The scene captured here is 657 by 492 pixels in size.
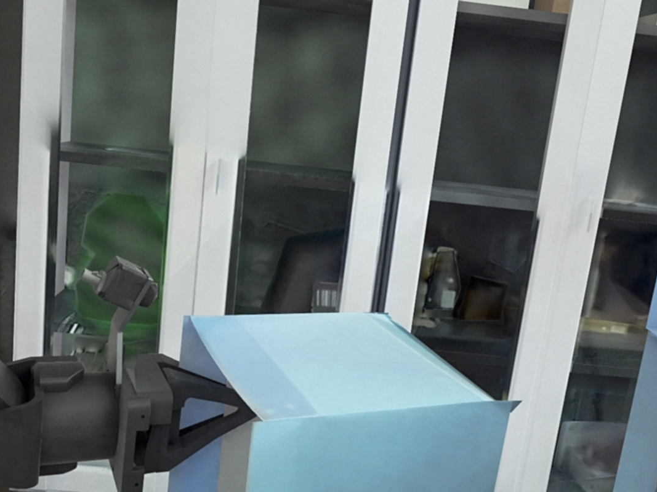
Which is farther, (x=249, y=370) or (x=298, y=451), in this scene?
(x=249, y=370)

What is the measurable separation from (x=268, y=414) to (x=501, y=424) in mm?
136

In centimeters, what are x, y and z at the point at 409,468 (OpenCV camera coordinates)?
(4.4, 12.1, 37.6)

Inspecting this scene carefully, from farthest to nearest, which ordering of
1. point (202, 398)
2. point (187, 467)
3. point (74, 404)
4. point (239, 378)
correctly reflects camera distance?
point (187, 467) > point (202, 398) > point (74, 404) > point (239, 378)

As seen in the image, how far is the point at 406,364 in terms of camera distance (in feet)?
1.408

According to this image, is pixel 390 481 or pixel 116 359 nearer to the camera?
pixel 390 481

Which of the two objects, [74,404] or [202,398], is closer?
[74,404]

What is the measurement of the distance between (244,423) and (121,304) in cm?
13.6

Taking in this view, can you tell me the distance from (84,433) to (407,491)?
0.199 metres

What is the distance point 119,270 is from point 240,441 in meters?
0.162

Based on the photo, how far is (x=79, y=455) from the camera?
1.416 feet

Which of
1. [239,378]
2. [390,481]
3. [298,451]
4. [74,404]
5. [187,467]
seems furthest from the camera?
[187,467]

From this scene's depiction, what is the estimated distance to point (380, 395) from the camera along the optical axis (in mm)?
377

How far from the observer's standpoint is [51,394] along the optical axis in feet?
1.392

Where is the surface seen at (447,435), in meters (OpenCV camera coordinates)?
(0.065, 0.104, 0.381)

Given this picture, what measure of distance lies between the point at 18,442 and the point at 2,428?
1.3cm

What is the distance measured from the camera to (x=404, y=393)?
384 millimetres

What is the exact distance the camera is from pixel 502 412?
0.392 metres

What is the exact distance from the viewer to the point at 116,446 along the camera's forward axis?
43.8 centimetres

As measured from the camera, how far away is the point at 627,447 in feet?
1.958

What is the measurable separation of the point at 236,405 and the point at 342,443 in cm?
15.4

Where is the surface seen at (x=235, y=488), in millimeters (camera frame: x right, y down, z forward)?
(-69, 180, 514)

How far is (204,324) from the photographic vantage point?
1.523 feet
